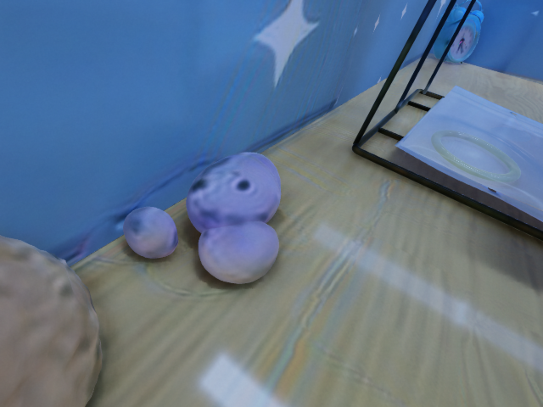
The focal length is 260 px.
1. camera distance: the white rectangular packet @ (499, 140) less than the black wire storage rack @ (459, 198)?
no
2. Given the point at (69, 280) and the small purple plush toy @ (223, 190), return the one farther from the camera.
the small purple plush toy @ (223, 190)
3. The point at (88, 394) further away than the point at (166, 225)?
no
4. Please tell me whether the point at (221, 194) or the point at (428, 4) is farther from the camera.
the point at (428, 4)
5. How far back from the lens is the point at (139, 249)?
approx. 12.0 centimetres
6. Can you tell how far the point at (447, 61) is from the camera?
approx. 62.2 centimetres
